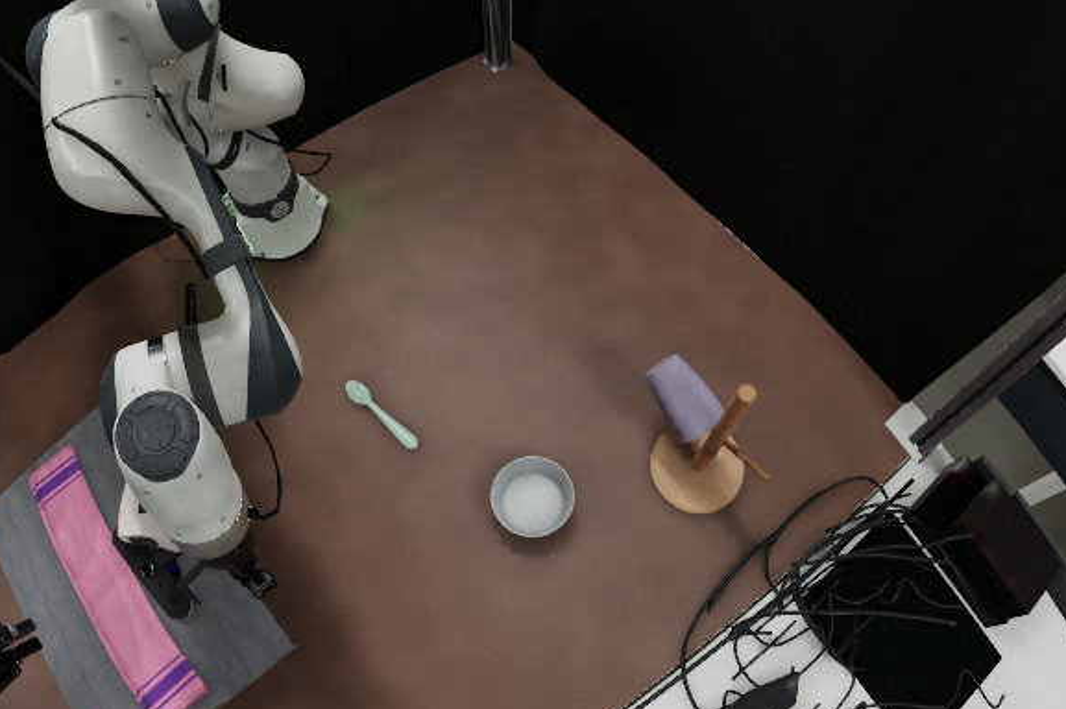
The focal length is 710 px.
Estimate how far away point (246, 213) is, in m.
1.10
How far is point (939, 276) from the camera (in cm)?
81.2
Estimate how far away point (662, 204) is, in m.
1.22
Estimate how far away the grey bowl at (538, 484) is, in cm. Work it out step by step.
True size ~ 11.9 cm
Edge pixels: (491, 496), (574, 496)
Size in pixels = 574 - 491 = 83 px
Distance from the camera = focal length * true size / size in pixels = 710 * 11.9 / 83 = 101.8 cm
